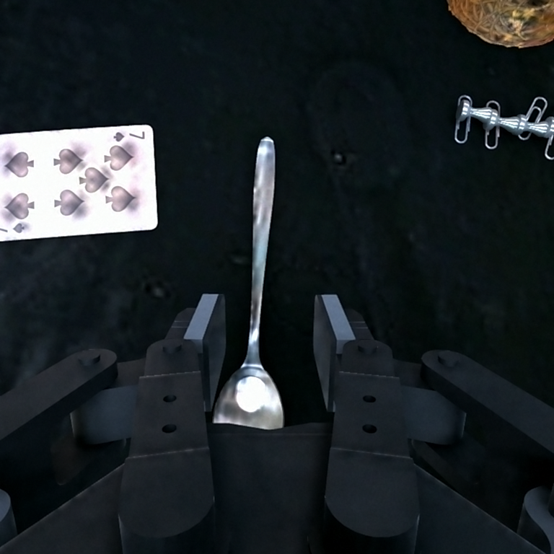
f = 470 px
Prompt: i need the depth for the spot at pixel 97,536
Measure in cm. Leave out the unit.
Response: 6.5

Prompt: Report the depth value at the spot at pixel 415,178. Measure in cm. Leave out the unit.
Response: 24.8

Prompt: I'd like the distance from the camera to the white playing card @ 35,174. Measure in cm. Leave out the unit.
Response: 24.0

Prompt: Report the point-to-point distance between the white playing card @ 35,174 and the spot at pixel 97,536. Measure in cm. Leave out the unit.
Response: 21.9

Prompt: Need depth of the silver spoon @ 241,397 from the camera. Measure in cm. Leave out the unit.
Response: 22.6

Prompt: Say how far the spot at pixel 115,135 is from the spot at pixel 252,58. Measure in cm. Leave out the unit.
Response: 8.5

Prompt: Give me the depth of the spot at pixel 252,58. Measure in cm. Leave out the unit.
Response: 25.6

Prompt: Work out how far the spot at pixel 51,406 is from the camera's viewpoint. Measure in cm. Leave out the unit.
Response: 9.3

